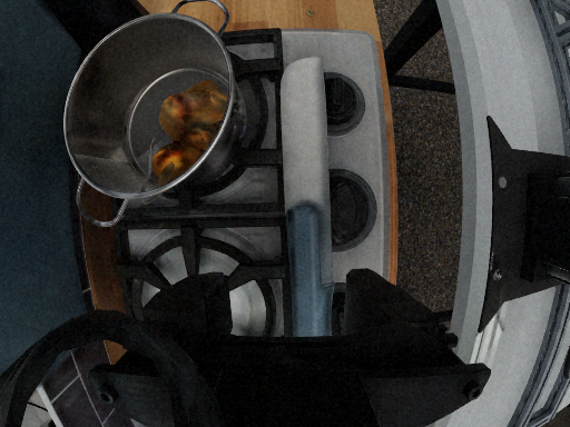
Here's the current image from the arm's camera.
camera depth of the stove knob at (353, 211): 175 mm
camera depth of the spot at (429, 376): 50 mm
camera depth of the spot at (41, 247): 124 mm
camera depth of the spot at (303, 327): 182 mm
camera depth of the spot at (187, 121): 129 mm
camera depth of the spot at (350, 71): 189 mm
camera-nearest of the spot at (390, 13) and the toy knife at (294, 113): the toy knife at (294, 113)
